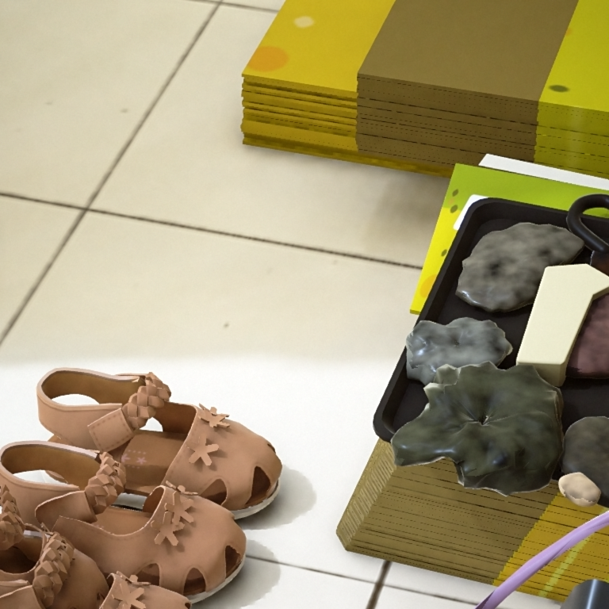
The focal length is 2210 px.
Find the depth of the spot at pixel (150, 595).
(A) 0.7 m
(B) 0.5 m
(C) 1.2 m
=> C
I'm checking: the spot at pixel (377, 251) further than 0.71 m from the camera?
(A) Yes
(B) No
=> A
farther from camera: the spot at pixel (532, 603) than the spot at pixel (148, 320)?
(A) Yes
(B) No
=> B
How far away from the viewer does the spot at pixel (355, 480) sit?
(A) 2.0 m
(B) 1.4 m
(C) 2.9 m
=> B
